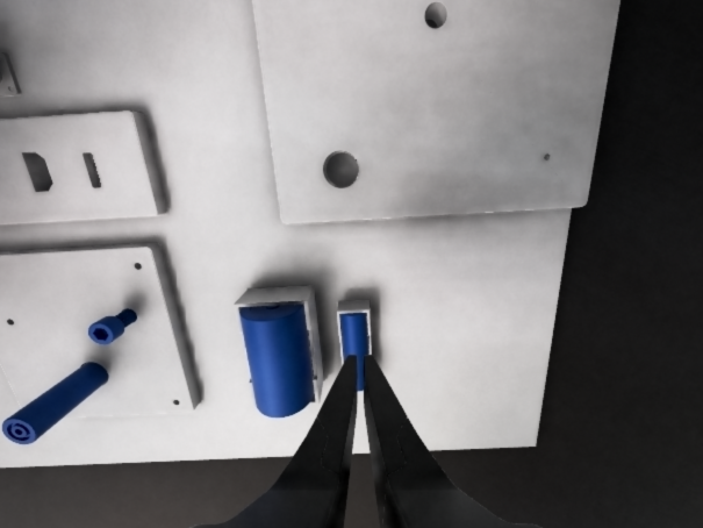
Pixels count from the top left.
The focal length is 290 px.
Quick one: depth of the spot at (609, 399)?
Answer: Roughly 7.8 in.
what is distance of the blue thick cylinder at pixel (287, 355) to the camera
Answer: Roughly 5.8 in.
Say how far the blue thick cylinder at pixel (287, 355) is from the spot at (659, 178).
Answer: Roughly 8.6 in.
I want to know how far the spot at (644, 248) is from the camera.
Answer: Roughly 6.5 in.
For this image, is the camera closer to the spot at (24, 385) or not, when compared with the spot at (51, 129)? (yes/no)
Answer: No.
What depth would a depth sensor at the camera report for the spot at (284, 245)?
Answer: Roughly 6.4 in.
i need the depth for the blue peg at pixel (87, 380)
Answer: Roughly 6.6 in.
Checking: how far is the spot at (659, 178) from my camera right now?
Answer: Roughly 6.1 in.
